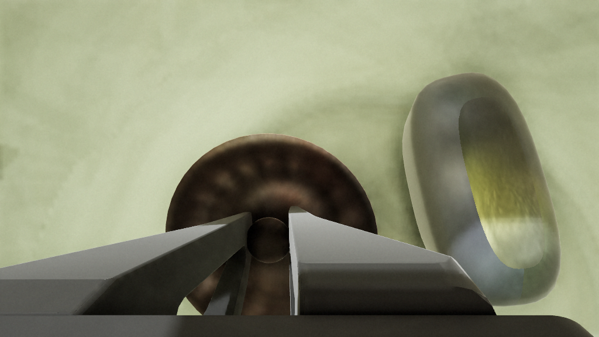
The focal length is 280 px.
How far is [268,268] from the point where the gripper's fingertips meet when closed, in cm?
1.8

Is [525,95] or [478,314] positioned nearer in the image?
[478,314]

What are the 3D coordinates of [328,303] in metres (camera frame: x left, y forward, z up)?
(-0.003, 0.027, -0.013)

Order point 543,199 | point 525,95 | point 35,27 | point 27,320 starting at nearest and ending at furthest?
1. point 27,320
2. point 35,27
3. point 543,199
4. point 525,95

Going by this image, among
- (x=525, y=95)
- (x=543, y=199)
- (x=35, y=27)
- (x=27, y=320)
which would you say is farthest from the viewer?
(x=525, y=95)

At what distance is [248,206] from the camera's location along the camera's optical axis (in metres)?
0.109

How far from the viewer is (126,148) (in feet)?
0.325

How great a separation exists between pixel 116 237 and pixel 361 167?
0.386ft

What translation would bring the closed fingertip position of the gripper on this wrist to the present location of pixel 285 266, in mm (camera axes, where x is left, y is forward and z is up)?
(-5, 3, -17)

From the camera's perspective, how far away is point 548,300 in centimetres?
12.6

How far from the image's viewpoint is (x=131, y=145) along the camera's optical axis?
10.1 centimetres

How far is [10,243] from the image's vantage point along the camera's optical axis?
0.246ft

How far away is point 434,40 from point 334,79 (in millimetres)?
49

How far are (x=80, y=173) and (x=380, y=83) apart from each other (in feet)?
0.442

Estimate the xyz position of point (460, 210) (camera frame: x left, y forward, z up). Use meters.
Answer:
(-0.055, 0.095, -0.014)

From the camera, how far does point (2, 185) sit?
7.0 cm

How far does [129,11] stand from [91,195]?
0.061m

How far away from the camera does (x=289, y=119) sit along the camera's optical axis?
0.516 ft

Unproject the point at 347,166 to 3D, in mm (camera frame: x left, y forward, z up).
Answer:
(-27, 152, 1)

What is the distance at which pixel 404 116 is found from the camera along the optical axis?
15.2 centimetres

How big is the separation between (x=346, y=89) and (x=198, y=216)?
9.9 cm

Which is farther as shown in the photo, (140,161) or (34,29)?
(140,161)

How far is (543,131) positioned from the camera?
0.125 metres

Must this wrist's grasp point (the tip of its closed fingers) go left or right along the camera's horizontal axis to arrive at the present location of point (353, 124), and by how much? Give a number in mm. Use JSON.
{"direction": "right", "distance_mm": 41}

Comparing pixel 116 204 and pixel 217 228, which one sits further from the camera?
pixel 116 204

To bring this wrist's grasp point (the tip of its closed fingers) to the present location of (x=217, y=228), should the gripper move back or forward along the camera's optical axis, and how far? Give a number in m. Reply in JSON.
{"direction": "back", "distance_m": 0.040}

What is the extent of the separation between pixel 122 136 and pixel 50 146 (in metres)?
0.021
